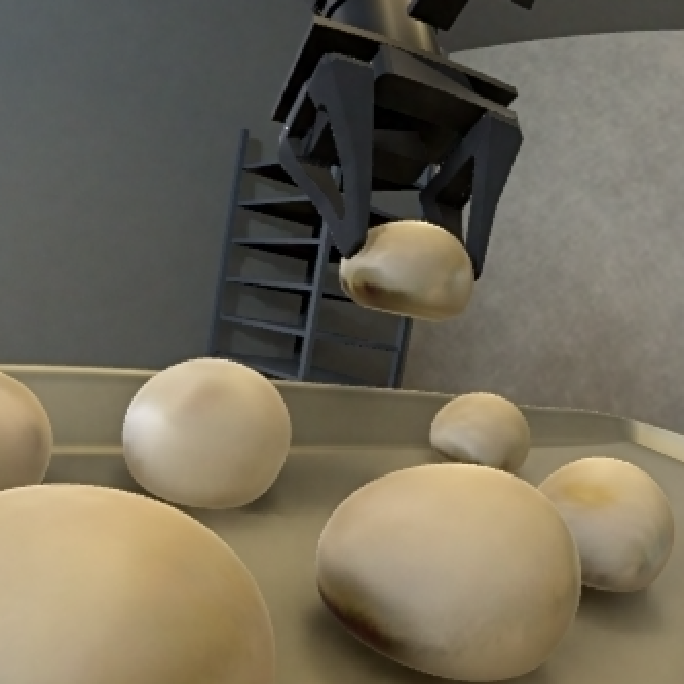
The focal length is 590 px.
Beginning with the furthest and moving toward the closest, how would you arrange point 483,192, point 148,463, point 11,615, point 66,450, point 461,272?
1. point 483,192
2. point 461,272
3. point 66,450
4. point 148,463
5. point 11,615

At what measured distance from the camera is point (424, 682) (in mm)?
99

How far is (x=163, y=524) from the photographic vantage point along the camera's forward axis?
0.063 m

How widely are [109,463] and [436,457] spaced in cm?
17.5

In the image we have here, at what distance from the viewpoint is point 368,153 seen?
0.720 ft

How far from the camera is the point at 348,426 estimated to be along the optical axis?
0.276 m

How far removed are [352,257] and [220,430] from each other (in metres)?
0.099

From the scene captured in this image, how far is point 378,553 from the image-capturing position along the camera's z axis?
9.6cm

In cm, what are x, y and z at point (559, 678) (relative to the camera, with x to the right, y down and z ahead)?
(5.2, 7.0, 10.9)

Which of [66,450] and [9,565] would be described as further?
[66,450]

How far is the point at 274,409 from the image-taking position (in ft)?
0.549

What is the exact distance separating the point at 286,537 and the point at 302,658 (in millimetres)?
58

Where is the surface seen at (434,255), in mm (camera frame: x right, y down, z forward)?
(34, -32, 214)

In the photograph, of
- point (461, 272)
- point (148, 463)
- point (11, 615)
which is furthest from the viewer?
point (461, 272)

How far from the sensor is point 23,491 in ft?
0.203

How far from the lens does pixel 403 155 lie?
278mm

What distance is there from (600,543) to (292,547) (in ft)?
0.288

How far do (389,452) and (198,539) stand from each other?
0.223m

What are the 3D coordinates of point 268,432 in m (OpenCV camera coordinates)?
(-0.021, 0.025, 0.162)

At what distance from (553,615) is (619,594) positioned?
0.097 meters

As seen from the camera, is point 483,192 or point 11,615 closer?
point 11,615

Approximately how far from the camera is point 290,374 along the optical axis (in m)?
2.179

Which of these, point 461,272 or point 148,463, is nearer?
point 148,463
